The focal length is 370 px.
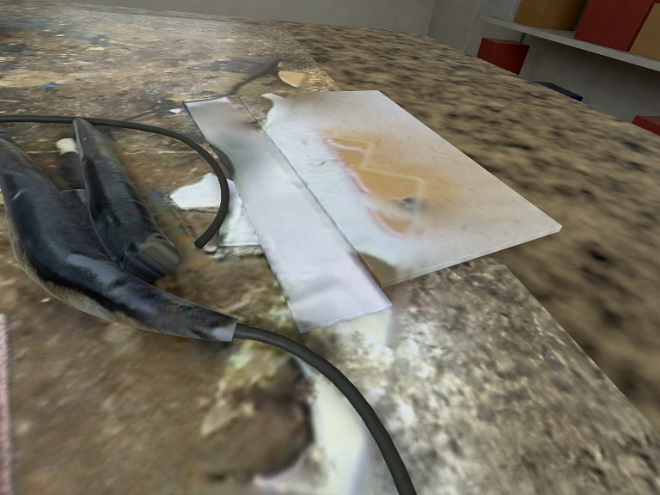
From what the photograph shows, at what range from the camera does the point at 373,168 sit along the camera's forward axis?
1.125ft

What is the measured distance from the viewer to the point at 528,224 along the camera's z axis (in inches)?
11.54

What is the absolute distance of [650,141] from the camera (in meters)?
0.537

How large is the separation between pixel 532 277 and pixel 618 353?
65mm

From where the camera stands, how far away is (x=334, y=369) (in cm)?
17.1

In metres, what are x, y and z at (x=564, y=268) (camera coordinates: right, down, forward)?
(0.169, 0.015, 0.269)

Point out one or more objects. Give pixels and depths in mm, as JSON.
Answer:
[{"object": "black cord", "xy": [379, 431], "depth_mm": 150}, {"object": "wide whitish sheet", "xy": [432, 211], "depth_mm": 293}]

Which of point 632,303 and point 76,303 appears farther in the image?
point 632,303

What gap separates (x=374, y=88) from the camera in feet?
1.989

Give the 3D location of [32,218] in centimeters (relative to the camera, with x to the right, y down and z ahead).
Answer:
(-16.3, -1.6, 20.3)

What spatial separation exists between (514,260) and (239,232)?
0.197 meters

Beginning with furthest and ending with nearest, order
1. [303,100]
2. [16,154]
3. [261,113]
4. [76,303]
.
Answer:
[303,100]
[261,113]
[16,154]
[76,303]

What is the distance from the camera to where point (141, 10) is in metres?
0.964

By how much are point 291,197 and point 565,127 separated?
1.552ft

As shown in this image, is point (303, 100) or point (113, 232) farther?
point (303, 100)

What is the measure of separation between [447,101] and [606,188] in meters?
0.281

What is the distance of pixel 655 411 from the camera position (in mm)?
183

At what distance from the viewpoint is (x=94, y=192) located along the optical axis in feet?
0.771
